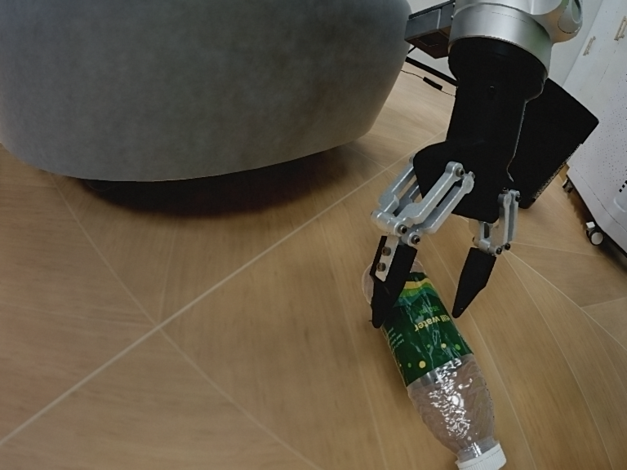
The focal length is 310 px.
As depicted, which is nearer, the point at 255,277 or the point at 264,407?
the point at 264,407

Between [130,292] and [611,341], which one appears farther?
[611,341]

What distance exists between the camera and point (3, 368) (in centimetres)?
11.8

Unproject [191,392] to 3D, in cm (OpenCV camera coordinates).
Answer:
(-7.4, 9.6, 16.4)

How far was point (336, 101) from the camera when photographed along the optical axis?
0.260 metres

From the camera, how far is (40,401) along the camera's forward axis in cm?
11.8

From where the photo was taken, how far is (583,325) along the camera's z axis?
33.5cm

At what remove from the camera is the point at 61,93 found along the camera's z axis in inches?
5.15

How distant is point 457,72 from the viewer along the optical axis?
0.172m

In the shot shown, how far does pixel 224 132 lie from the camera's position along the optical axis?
19.9 cm

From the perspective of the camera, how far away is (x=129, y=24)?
118mm

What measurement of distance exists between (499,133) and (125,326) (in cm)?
26.8

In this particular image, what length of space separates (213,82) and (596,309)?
2.102 feet

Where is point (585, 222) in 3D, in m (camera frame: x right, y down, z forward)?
(0.906, -0.042, 0.767)

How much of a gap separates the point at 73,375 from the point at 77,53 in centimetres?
18.9

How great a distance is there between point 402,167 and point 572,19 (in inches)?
15.59

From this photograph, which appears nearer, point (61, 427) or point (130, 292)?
point (61, 427)
